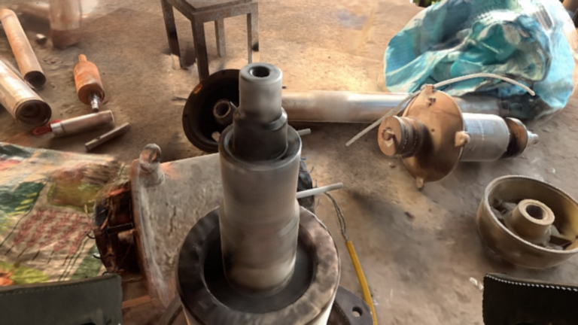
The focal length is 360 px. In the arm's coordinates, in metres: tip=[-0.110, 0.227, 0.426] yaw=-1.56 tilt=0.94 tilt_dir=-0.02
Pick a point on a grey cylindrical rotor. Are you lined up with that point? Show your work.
Grey cylindrical rotor: pixel (228, 278)
Spot straight below the gripper: below the image
Offset right in the image: about -0.035 m
Offset up in the image: about 0.067 m
Image right, in the arm's axes = (cos(yaw), sin(yaw)) = (cos(-1.56), sin(-1.56)) = (0.011, -1.000)
Image up, in the arm's axes = (-sin(yaw), cos(yaw)) = (1.000, 0.011)
Move = offset right * image right + offset up * image up = -0.035 * (0.011, -1.000) + 0.067 * (1.000, 0.011) = (0.067, 0.036) m
Goal = tip + move = (-0.110, 0.227) + (0.067, 0.036) = (-0.043, 0.263) m
Distance to move = sqrt(0.067^2 + 0.036^2) = 0.076 m
Lined up (within 0.02 m)? 0.076 >= 0.02, so no
